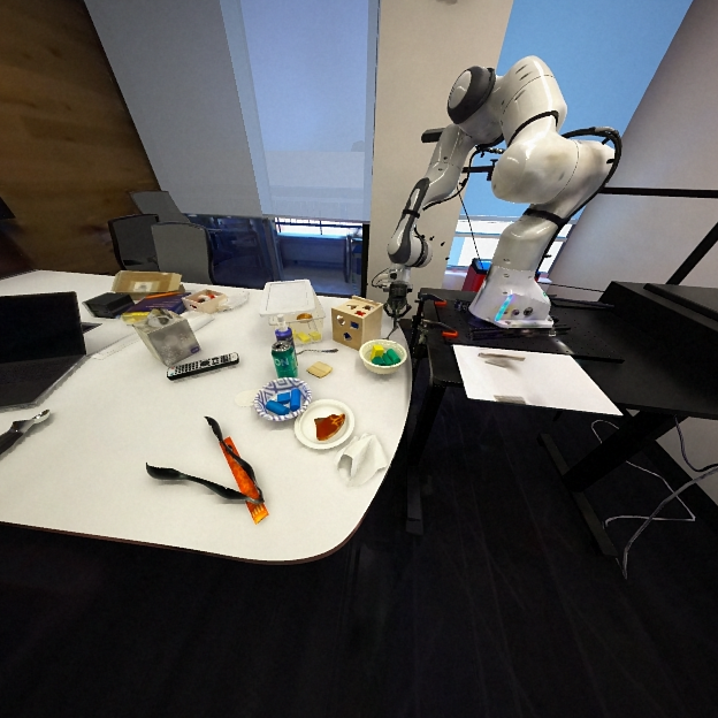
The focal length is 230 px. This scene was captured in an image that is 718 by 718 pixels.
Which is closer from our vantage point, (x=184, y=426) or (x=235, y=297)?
(x=184, y=426)

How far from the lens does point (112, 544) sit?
38.46 inches

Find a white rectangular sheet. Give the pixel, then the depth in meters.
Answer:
[509,386], 0.523 meters

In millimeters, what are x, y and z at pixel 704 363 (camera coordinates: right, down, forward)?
(879, 15, 601)

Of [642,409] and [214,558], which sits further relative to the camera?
[214,558]

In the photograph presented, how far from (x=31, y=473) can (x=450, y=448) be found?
156.2 cm

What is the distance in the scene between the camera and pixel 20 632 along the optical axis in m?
0.779

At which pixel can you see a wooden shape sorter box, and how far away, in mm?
(368, 321), 819 mm

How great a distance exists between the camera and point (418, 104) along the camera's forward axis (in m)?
1.524

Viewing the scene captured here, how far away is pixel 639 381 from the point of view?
55.8 centimetres

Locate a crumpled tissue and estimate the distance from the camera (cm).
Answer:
[354,466], 49.5 cm

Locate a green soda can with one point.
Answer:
[287,366]

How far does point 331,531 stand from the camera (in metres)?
0.420

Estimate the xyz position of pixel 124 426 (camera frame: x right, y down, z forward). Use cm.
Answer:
(-60.1, 17.7, 58.6)

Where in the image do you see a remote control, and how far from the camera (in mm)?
(186, 367), 734 mm

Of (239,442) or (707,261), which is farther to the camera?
(707,261)

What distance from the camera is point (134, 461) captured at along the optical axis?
20.19 inches

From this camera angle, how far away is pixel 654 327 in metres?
0.725

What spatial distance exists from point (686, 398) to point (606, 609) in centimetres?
95.2

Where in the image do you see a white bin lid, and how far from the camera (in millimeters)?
(273,296), 956 millimeters

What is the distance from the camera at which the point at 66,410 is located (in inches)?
24.46

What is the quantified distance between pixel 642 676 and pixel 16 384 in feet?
7.079

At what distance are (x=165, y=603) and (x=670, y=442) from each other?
2.502 metres
